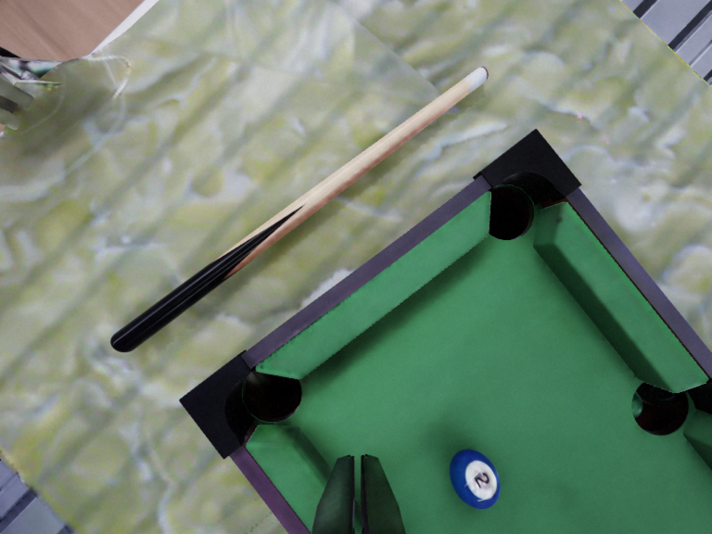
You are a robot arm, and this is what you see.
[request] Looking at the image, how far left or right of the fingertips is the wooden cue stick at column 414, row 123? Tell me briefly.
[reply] 0.044 meters right or so.
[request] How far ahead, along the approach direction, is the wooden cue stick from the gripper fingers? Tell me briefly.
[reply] It's 0.109 meters.
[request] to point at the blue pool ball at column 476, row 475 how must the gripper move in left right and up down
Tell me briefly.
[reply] Adjust 0.060 meters right and 0.015 meters down.
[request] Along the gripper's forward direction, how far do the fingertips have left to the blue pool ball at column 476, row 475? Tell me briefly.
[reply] 0.012 meters more.
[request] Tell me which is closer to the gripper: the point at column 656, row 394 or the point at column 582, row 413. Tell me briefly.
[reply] The point at column 582, row 413 is nearer.
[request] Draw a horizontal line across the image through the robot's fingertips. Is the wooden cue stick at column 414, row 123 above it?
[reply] Yes.
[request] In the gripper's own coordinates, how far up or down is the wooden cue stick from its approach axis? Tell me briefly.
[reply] 0.186 meters up in the tool frame.
